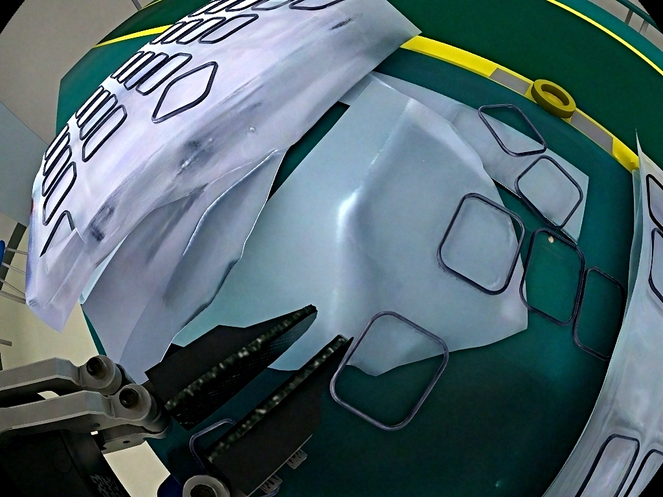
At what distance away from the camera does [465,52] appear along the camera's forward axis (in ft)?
0.56

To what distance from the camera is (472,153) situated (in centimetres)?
12.6

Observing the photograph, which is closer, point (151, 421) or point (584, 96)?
point (151, 421)

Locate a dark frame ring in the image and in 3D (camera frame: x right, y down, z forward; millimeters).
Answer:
[343,404], at (5, 61, 95)

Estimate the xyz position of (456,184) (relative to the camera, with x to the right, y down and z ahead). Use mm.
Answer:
(62, -32, 123)

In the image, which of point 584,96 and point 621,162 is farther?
point 584,96

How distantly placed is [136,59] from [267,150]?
0.22 metres

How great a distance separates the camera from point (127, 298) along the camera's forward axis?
11.6 centimetres

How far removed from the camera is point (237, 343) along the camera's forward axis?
6.8 centimetres

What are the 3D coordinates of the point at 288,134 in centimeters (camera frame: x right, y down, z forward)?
(-2.4, -6.3, 14.0)

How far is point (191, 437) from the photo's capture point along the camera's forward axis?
0.10m

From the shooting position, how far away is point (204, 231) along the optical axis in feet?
0.39

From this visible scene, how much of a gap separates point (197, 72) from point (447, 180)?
5.99 inches

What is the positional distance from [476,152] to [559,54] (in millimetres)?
229

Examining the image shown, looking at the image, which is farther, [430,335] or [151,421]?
[430,335]

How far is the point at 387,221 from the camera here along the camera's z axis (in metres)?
0.12

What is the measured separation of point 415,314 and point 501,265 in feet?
0.15

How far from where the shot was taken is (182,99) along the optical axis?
0.11 meters
